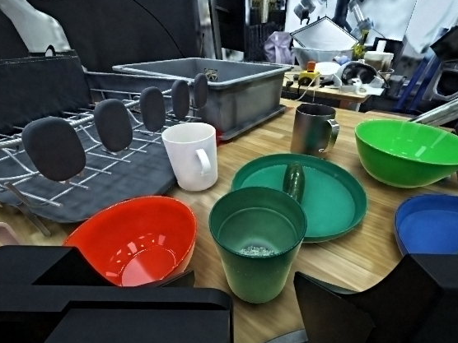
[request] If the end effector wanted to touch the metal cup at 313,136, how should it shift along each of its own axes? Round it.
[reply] 11 cm right / 4 cm up / 25 cm forward
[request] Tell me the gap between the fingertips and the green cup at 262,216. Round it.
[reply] 6 cm
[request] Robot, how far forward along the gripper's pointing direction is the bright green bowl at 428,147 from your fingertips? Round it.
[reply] 23 cm
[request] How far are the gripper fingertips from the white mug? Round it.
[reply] 17 cm
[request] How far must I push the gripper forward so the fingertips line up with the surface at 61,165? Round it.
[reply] 7 cm
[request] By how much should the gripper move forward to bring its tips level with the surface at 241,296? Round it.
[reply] 1 cm
